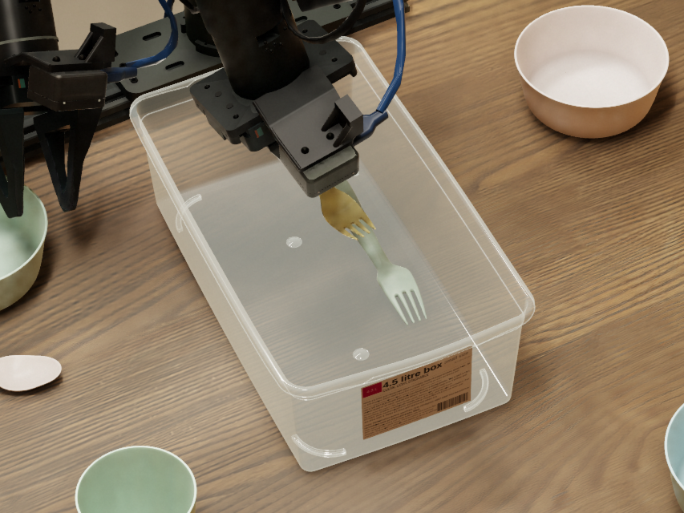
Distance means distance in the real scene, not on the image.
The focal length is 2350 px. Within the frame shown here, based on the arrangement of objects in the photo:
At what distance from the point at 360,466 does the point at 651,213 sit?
1.057ft

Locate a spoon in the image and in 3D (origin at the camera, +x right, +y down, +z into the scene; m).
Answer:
(5, 370), at (-0.236, 0.080, 1.646)

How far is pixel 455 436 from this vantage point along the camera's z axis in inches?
63.18

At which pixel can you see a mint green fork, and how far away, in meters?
(393,283), 1.683 meters

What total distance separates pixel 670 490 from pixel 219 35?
428mm

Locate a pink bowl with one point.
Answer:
(628, 66)

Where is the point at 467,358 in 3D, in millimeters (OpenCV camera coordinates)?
(83, 68, 1554)

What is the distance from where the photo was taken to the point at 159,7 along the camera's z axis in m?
3.092

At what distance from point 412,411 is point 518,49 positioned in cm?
36.6

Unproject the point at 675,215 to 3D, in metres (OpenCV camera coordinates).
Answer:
(0.248, -0.031, 1.747)

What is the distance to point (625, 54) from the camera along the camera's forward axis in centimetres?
184.9

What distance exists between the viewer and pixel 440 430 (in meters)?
1.609

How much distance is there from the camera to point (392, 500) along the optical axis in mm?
1568

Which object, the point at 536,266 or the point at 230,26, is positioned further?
the point at 536,266

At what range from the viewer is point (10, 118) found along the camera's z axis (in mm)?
1624

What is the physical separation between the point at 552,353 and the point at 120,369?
30.4cm

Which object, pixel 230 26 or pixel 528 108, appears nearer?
pixel 230 26

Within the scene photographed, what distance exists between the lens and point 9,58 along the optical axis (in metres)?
1.626

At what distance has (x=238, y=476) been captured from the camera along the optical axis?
5.197 feet

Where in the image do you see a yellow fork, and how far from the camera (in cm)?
(347, 208), 165.4 cm
